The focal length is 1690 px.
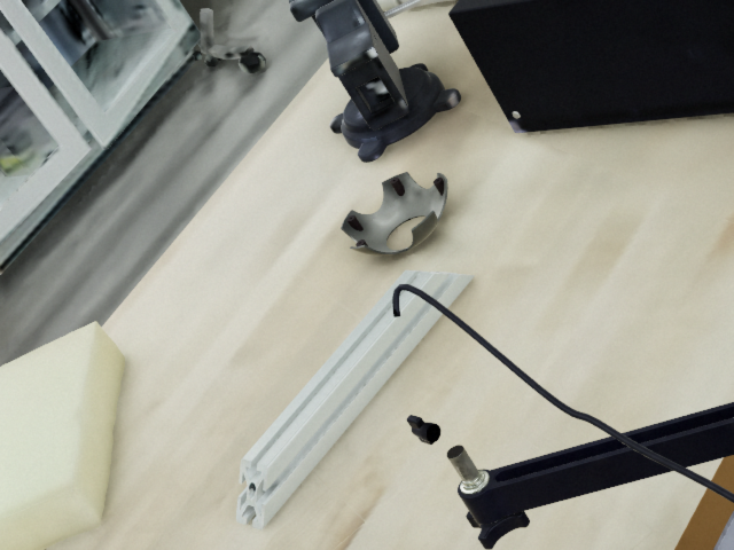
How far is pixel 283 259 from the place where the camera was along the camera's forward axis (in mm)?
1698

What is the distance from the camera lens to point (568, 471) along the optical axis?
101.7cm

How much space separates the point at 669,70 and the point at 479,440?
39.4 cm

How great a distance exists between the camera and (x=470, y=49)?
1.60 m

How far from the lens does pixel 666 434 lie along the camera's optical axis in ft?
3.30

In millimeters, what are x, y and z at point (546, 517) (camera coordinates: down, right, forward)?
(173, 128, 1206)

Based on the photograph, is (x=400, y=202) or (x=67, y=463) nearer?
(x=67, y=463)

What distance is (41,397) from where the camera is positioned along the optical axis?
1.62 m

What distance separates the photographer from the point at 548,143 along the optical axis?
1608mm

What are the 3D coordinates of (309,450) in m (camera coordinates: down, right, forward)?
(0.145, -0.048, 1.391)

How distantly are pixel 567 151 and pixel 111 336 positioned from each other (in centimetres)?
51.8

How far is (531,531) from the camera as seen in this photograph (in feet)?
3.95

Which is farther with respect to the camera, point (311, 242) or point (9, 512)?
point (311, 242)

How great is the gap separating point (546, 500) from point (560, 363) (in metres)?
0.31

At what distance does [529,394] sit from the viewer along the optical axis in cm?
132.5

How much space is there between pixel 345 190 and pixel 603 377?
52.0 centimetres

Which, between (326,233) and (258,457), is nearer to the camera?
(258,457)
